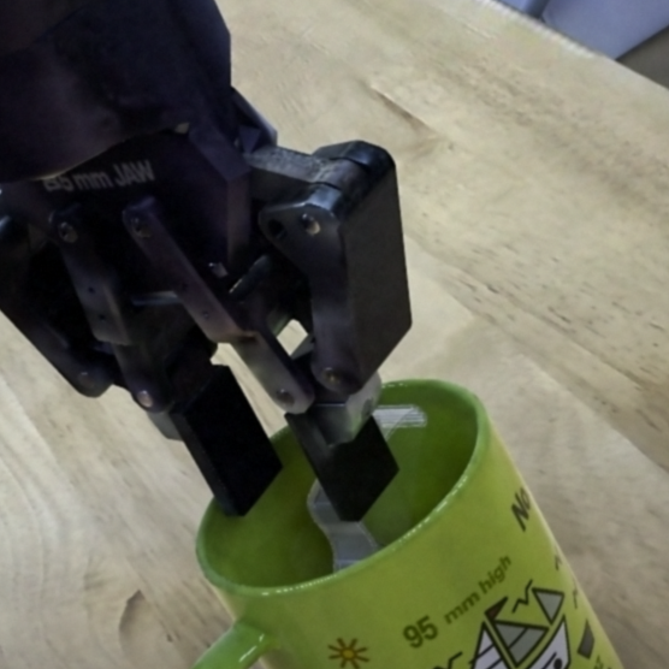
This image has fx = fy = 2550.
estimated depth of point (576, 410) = 0.825m.
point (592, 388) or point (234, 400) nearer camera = Point (234, 400).
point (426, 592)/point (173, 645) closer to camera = Point (426, 592).
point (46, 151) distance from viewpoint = 0.586m.
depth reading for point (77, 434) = 0.973m.
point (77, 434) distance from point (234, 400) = 0.305m.
